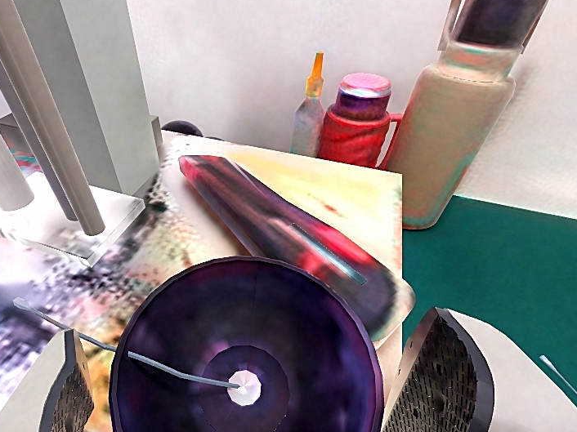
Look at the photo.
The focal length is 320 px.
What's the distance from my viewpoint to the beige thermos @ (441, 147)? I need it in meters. Looks like 0.360 meters.
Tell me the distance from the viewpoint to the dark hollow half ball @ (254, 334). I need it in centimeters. The depth is 12.4 centimeters.
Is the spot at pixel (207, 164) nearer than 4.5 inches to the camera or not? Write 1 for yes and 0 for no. 0
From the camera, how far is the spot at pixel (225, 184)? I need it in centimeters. Roughly 17.9 centimeters.
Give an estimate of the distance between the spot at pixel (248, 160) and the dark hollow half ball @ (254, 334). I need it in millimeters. It's about 139 millimeters.
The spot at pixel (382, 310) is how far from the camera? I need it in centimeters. The depth is 13.0 centimeters.
